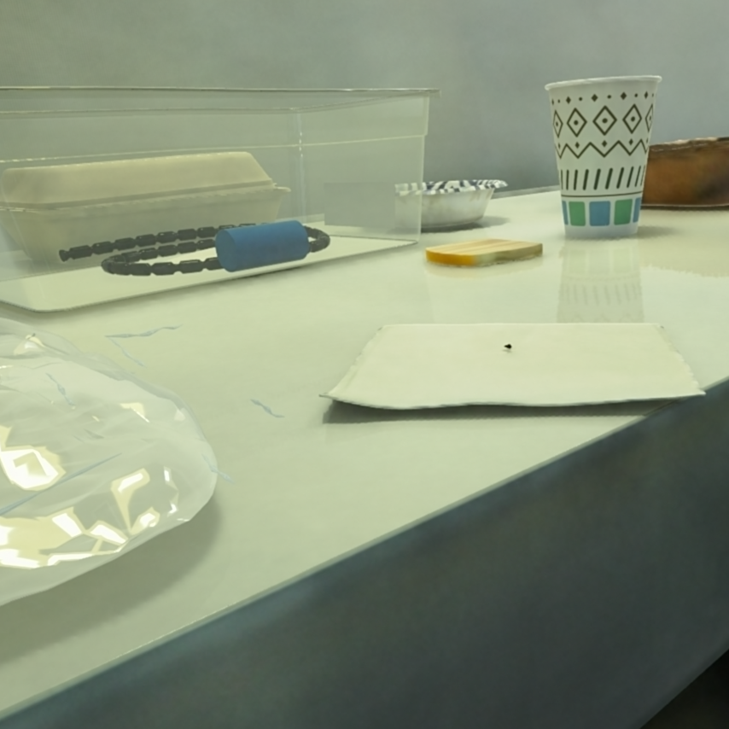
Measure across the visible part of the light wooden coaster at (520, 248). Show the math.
Physical span ≈ 8.2 cm
Edges: (426, 258), (542, 245)
Span in the image = √((542 − 426)² + (258 − 245)²) = 117 px
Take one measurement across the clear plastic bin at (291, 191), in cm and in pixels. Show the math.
Physical span ≈ 11.6 cm
Edges: (179, 88), (179, 289)
Span in the image = 289 − 88 = 201 px
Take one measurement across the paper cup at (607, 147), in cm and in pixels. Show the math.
Physical span ≈ 11.6 cm
Edges: (602, 77), (615, 236)
Span in the image = √((615 − 602)² + (236 − 77)²) = 160 px
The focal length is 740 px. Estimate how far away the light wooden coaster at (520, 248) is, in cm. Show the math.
Distance = focal length × physical span / span in the image = 740 × 8.2 / 117 = 51.9 cm
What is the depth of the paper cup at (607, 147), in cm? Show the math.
Distance = focal length × physical span / span in the image = 740 × 11.6 / 160 = 53.6 cm
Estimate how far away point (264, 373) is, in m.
0.285
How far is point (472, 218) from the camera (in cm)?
72.7
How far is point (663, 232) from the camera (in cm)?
60.3
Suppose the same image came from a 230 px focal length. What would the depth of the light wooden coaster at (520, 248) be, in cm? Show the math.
Distance = focal length × physical span / span in the image = 230 × 8.2 / 117 = 16.1 cm
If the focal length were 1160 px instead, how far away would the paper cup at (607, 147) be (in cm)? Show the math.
Distance = focal length × physical span / span in the image = 1160 × 11.6 / 160 = 84.1 cm
